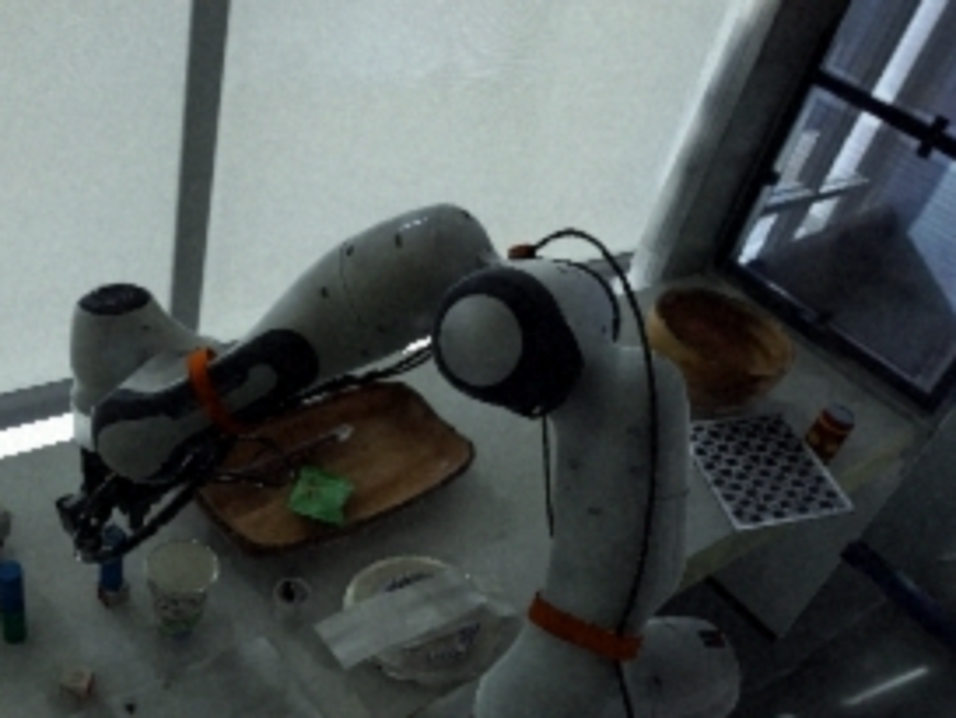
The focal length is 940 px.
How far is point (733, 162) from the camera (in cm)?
215.0
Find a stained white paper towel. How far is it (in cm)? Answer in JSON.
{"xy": [257, 702], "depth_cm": 116.8}
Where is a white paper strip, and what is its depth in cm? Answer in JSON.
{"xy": [344, 642], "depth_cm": 122.3}
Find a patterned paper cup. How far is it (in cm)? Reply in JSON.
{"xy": [187, 565], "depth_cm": 120.9}
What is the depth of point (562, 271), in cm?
75.9
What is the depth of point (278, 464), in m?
1.448
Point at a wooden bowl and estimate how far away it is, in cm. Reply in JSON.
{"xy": [726, 348], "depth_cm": 201.4}
